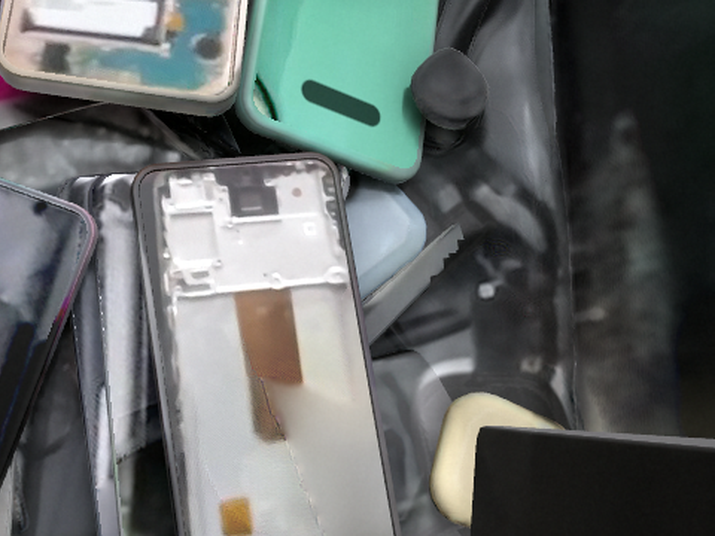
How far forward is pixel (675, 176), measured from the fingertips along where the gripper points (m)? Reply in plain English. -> Approx. 0.189 m.
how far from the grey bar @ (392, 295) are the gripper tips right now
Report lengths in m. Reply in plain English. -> My estimate: 0.276 m.
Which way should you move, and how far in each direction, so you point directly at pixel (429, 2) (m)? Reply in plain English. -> That's 0.086 m right and 0.063 m up.
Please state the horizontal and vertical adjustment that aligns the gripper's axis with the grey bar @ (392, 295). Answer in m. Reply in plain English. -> Move the gripper 0.069 m right and 0.049 m down.
